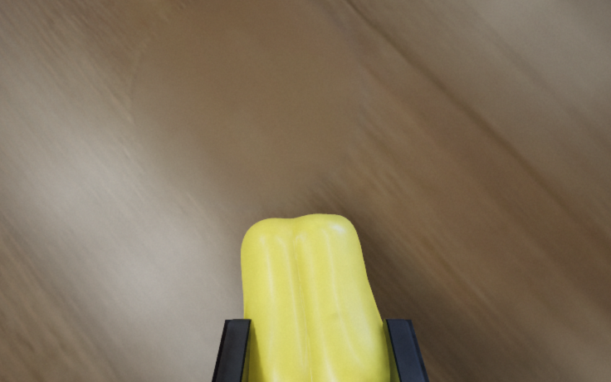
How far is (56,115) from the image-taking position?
0.188 metres

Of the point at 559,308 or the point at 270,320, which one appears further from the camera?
the point at 559,308

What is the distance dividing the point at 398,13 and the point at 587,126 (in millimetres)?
100

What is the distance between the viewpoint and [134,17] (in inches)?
7.62

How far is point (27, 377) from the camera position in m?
0.175

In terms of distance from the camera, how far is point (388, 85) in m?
0.189

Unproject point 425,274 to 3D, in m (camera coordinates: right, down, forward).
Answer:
(0.052, 0.036, 0.179)

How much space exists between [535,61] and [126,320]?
0.217 m

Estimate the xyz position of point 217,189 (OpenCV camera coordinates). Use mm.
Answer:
(-40, -1, 184)

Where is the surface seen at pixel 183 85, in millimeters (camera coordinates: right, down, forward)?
(-56, -48, 190)

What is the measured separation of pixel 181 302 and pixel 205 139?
73 mm

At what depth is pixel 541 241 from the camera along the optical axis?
18.0 centimetres

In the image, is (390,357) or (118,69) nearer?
(390,357)

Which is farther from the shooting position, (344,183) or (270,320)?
(344,183)

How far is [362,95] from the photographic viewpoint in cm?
18.9

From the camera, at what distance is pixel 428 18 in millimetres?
193

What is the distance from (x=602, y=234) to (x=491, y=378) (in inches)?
3.13

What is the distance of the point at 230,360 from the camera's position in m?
0.102

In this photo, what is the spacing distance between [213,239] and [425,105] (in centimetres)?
11.3

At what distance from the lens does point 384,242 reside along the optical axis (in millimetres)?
181

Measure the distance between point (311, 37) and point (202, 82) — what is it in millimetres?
55
